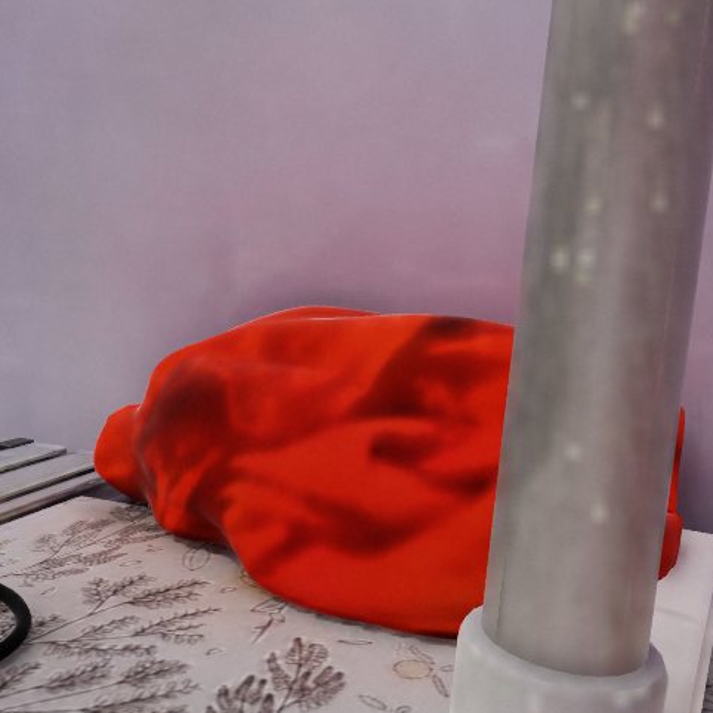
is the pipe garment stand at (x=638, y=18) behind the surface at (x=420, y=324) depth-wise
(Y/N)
N.
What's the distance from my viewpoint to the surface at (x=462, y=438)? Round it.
Roughly 23 cm.
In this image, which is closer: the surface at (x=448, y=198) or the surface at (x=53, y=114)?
The surface at (x=448, y=198).
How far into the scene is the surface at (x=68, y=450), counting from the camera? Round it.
Roughly 41 cm.
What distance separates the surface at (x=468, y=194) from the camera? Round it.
Roughly 32 cm.
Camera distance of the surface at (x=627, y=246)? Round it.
Roughly 9 cm.
